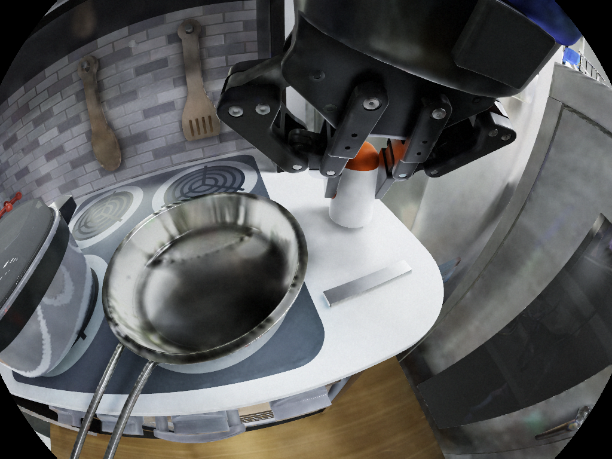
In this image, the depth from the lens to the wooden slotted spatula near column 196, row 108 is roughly twenty-three centimetres.
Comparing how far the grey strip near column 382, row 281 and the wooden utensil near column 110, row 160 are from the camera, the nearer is the grey strip.
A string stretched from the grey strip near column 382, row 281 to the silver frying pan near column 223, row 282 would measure nine centimetres.
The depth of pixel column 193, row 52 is eighteen centimetres.
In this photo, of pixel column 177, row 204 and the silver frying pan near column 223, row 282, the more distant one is pixel column 177, row 204.
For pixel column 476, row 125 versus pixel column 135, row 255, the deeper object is pixel column 135, row 255.
